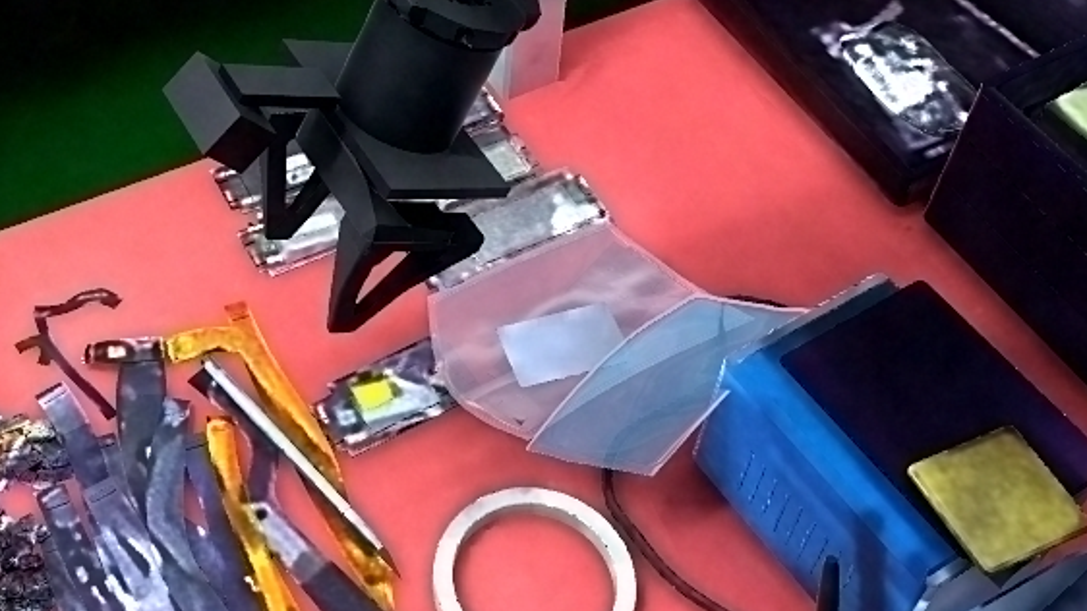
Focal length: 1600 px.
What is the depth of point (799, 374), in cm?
77.3
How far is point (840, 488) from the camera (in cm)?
73.7
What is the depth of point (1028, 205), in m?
0.874
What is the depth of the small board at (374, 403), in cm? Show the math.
True size ~ 7.4 cm
Endpoints: (323, 429), (438, 371)
Apparent size = sqrt((438 - 323)**2 + (429 - 371)**2) = 129 px
Distance = focal length * true size / apparent size = 1600 * 7.4 / 129 = 91.8 cm
